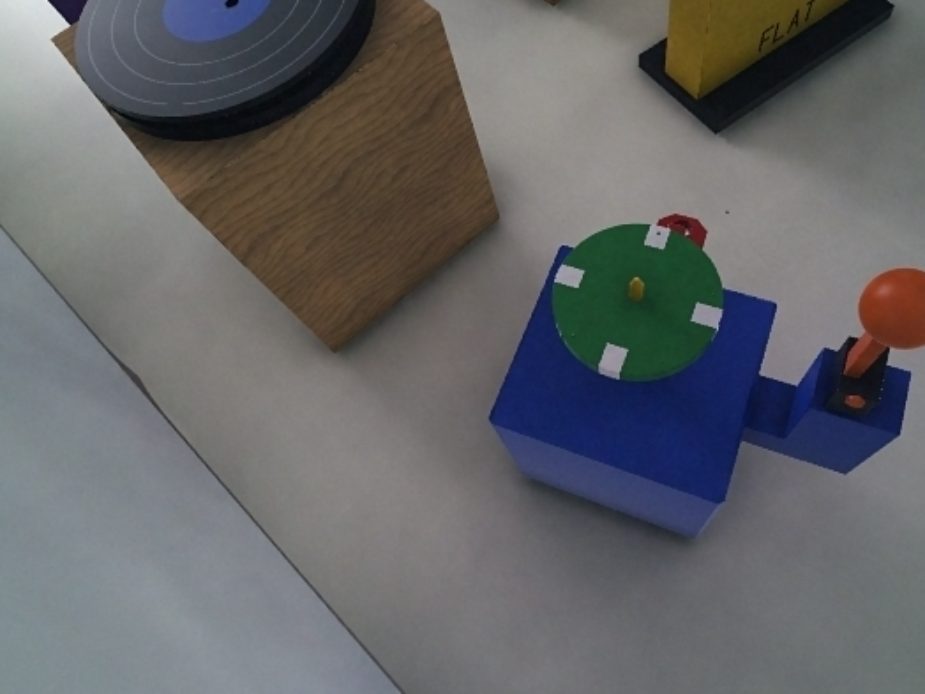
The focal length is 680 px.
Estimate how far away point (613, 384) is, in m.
0.315
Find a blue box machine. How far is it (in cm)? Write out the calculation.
Position in the image: (613, 399)
Edge pixels: (536, 303), (896, 437)
Span in the image = √((896 - 536)² + (437 - 303)²) = 384 px
Real span ≈ 16.4 cm
Distance from the camera = focal length · real span / span in the image = 680 · 16.4 / 384 = 29.0 cm
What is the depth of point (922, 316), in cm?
18.8
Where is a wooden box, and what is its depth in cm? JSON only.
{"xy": [346, 200], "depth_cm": 38.1}
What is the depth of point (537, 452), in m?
0.338
